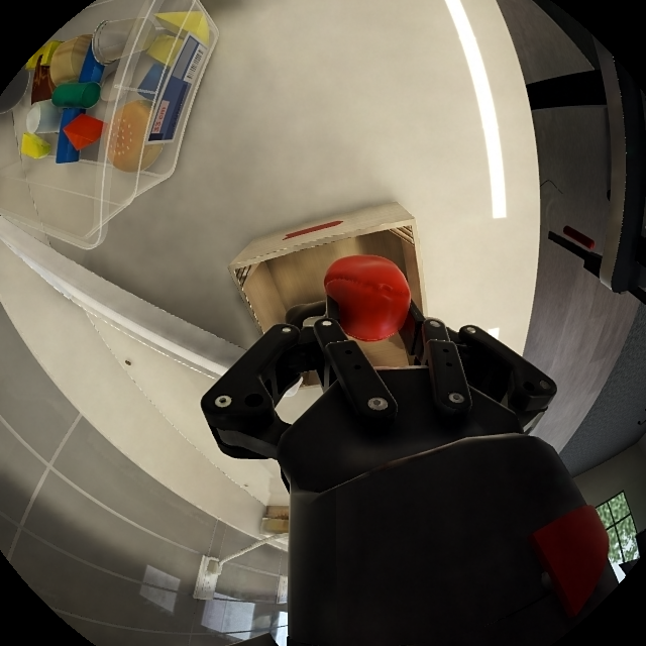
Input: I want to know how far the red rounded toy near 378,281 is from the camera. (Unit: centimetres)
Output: I'd estimate 13.0 centimetres.
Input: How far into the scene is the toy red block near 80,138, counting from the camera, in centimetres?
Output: It's about 13.8 centimetres away.
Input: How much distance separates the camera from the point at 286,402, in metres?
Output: I'd estimate 0.362 metres.
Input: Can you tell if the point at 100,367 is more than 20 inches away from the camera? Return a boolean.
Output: false
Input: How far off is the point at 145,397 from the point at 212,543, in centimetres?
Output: Looks like 38.0 centimetres.
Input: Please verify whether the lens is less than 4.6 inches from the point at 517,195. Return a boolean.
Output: false
